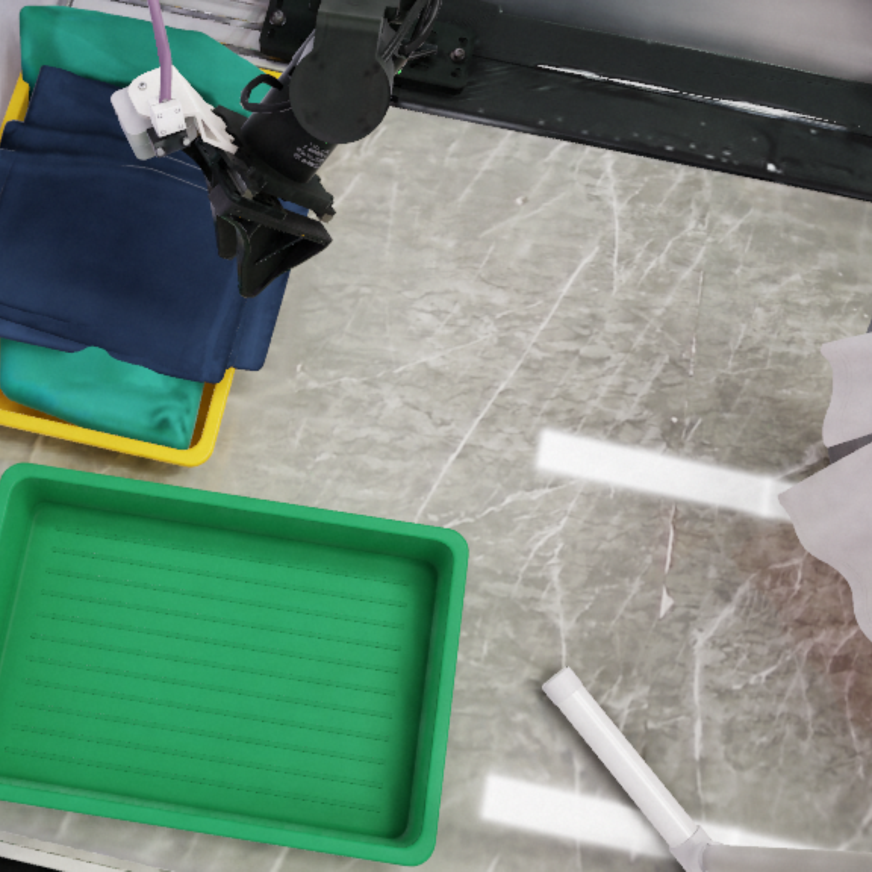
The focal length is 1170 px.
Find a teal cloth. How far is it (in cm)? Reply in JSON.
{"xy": [138, 392], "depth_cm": 94.3}
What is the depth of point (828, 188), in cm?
109.1
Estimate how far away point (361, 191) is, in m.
1.079
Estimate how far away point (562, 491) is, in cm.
99.5
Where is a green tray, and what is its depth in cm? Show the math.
Position in the image: (87, 645)
Edges: (178, 829), (231, 495)
Apparent size = √((231 - 178)² + (829 - 495)²) = 338 px
Physical size ≈ 25.2 cm
Distance = focal length · physical size / apparent size = 1170 · 25.2 / 338 = 87.2 cm
